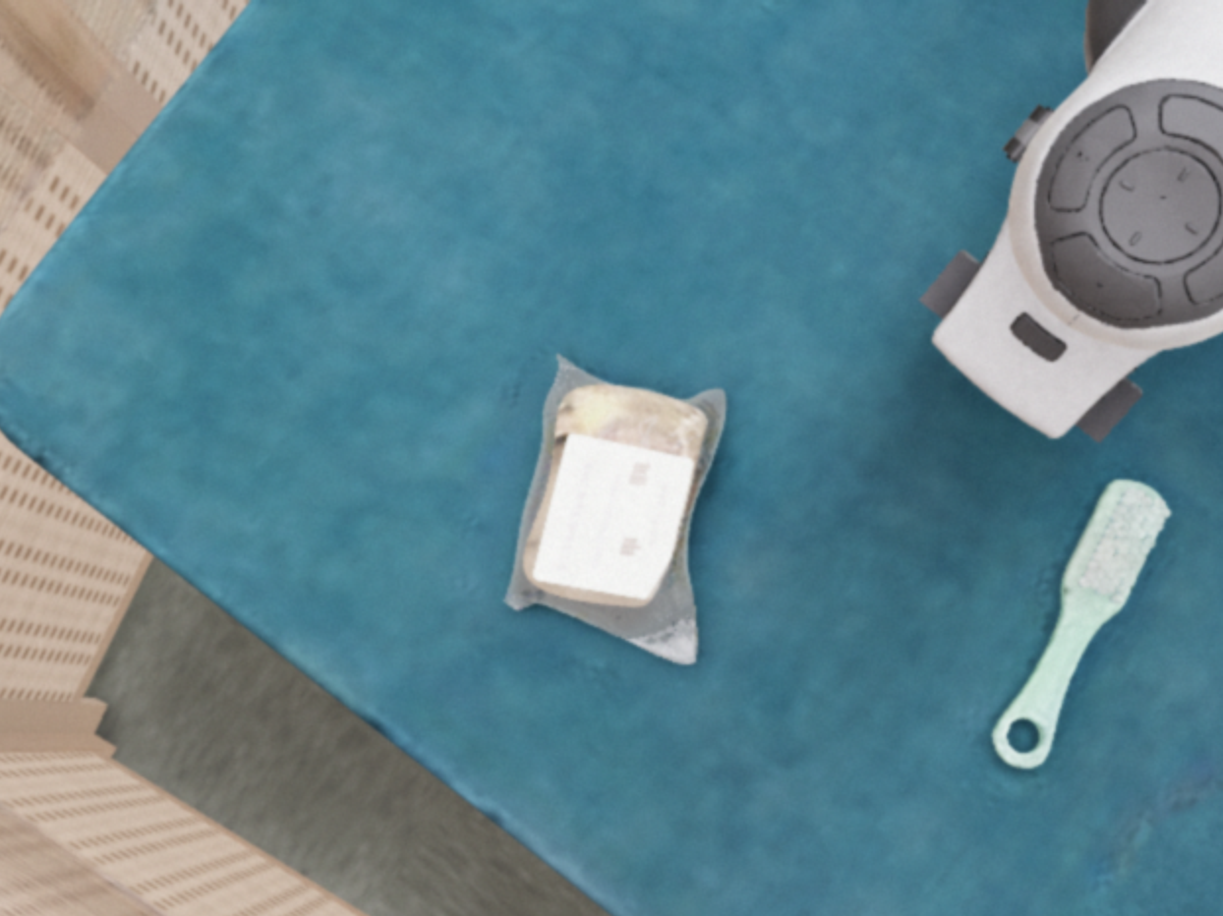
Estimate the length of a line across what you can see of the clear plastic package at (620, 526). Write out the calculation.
Physical size ~ 12.9 cm
Opposite edges: (600, 628), (649, 389)
Apparent size = sqrt((649 - 600)**2 + (628 - 389)**2) = 244 px
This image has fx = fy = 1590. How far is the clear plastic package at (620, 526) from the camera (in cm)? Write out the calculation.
Depth = focal length * physical size / apparent size = 1590 * 12.9 / 244 = 84.1 cm
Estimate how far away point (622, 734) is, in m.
0.85
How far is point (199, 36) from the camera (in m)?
1.22
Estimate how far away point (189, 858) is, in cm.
136.1
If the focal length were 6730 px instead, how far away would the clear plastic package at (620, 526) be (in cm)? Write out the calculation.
Depth = focal length * physical size / apparent size = 6730 * 12.9 / 244 = 355.8 cm
